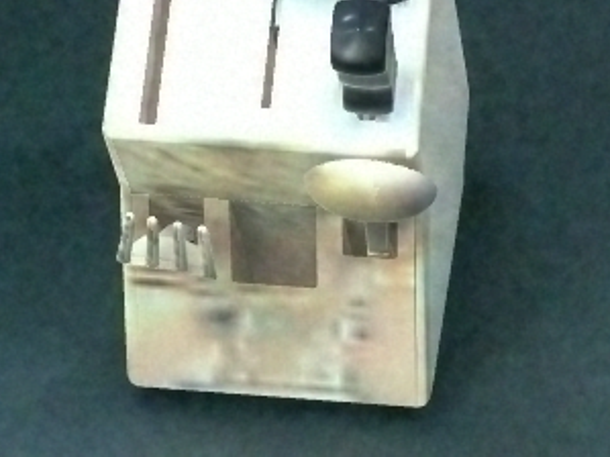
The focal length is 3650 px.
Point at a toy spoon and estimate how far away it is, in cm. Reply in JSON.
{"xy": [349, 190], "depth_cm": 83.4}
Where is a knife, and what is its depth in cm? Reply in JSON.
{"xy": [374, 47], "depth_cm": 78.0}
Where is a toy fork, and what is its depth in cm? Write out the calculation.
Location: (156, 254)
Edge pixels: (121, 236), (211, 253)
Size in pixels = sqrt((211 - 121)^2 + (253 - 236)^2) = 92 px
Actual size: about 2.1 cm
Depth = focal length * actual size / size in pixels = 3650 * 2.1 / 92 = 83.3 cm
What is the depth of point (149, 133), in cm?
83.7
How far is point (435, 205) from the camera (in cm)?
88.7
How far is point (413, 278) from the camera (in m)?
0.88
